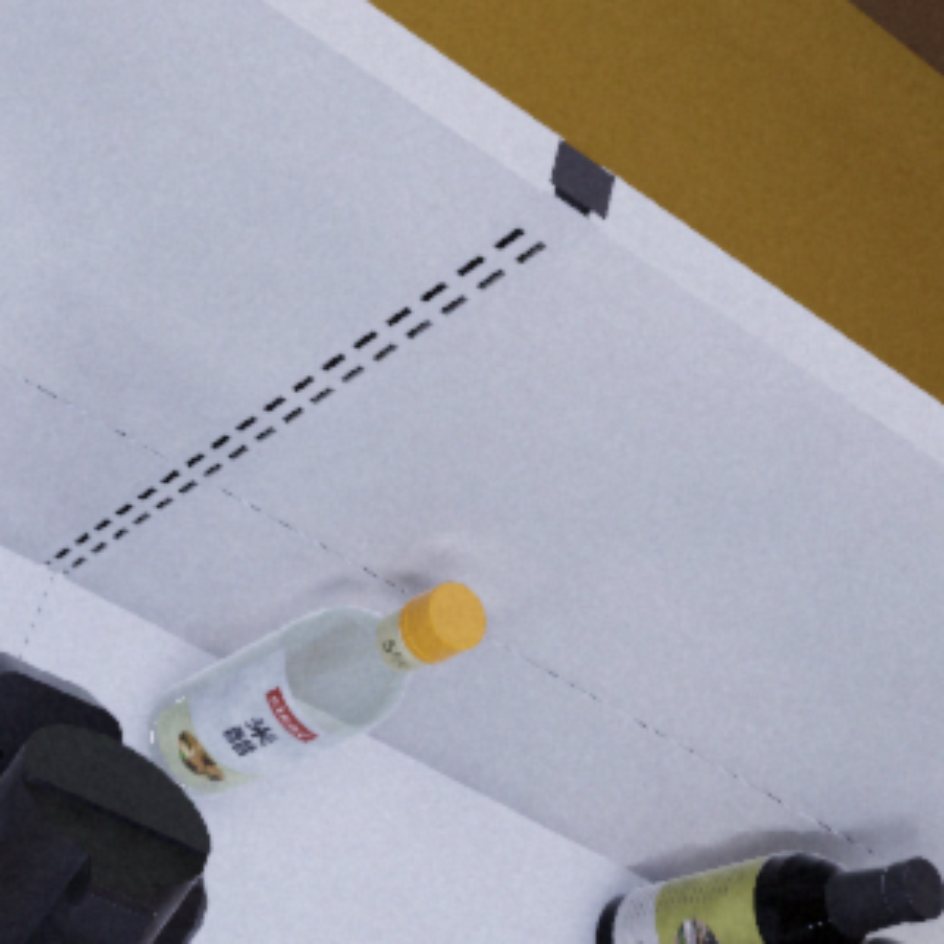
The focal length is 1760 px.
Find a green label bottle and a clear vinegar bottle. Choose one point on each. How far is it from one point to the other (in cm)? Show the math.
Green label bottle: pixel (816, 904), depth ≈ 98.4 cm
Clear vinegar bottle: pixel (246, 707), depth ≈ 90.3 cm
Difference in the image plane ≈ 33.7 cm
Depth difference = 98.4 - 90.3 = 8.1 cm
Straight-line distance = √(difference in the image plane² + depth difference²) = √(33.7² + 8.1²) = 34.7 cm
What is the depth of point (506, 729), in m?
1.026
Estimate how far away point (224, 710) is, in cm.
91.8
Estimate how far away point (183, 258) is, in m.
0.741
